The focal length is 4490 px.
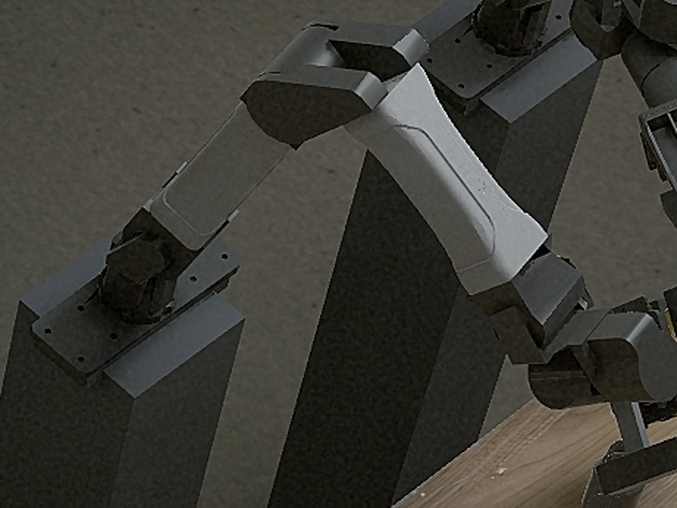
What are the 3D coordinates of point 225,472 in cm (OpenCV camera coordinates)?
(-12.3, 23.8, 490.5)

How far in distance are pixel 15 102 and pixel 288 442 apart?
0.750m

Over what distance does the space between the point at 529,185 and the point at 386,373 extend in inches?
11.47

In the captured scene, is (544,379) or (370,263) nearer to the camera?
(544,379)

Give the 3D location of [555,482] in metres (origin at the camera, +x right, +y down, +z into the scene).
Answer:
(0.187, 0.196, 3.853)

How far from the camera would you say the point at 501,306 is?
11.750 ft

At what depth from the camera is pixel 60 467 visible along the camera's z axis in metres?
3.972

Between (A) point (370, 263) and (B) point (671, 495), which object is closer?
(B) point (671, 495)

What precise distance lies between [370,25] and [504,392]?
59.95 inches

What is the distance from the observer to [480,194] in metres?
3.557

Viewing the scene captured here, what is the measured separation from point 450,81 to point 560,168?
0.236 m

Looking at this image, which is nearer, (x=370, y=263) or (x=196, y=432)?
(x=196, y=432)

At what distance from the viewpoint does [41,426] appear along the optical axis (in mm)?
3959

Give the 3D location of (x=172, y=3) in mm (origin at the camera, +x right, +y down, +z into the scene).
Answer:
(-198, -298, 5342)

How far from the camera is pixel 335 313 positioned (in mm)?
4457

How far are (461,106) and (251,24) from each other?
1250 millimetres

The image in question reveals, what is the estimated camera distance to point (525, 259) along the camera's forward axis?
11.707 ft

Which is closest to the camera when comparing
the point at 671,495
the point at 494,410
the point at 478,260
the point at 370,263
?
the point at 478,260

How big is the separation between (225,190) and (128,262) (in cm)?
14.3

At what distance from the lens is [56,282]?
3899 millimetres

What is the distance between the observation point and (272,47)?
5.325 m

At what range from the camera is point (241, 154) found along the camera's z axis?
3654 mm

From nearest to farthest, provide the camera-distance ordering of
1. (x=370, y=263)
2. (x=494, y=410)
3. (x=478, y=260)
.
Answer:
(x=478, y=260) < (x=370, y=263) < (x=494, y=410)
